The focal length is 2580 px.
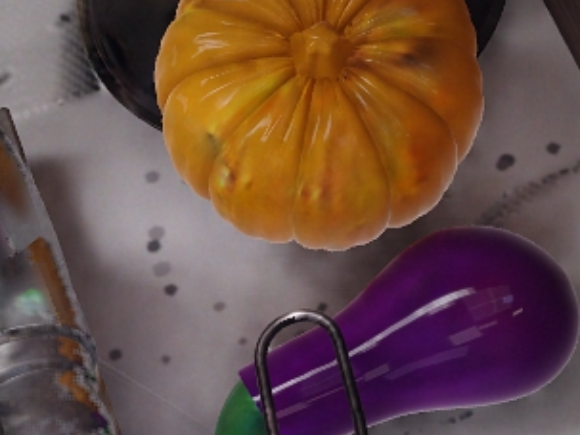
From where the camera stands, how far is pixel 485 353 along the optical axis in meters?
0.467

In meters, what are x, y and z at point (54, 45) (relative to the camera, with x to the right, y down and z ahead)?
(-0.051, -0.037, 0.557)

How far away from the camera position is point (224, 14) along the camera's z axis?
0.488 meters

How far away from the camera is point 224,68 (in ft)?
1.588

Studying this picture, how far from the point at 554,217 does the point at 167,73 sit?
8.4 cm

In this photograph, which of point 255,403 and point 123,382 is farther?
point 123,382

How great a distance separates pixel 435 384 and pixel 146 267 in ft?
0.255

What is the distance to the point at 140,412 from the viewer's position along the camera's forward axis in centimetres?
50.2

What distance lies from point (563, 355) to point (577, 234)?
0.140ft

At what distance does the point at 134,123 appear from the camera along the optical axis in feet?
1.779

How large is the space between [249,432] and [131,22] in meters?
0.112

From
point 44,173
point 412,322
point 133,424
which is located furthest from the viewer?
point 44,173

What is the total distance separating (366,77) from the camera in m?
0.483

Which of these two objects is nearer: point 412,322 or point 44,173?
point 412,322

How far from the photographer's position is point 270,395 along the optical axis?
0.456 m

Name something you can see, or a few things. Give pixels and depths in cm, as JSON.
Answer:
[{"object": "orange pumpkin", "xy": [251, 85], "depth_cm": 48.2}, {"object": "purple eggplant", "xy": [508, 307], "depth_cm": 46.7}]

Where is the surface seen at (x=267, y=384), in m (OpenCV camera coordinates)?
(-0.004, 0.029, 0.457)

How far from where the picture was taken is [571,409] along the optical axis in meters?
0.490
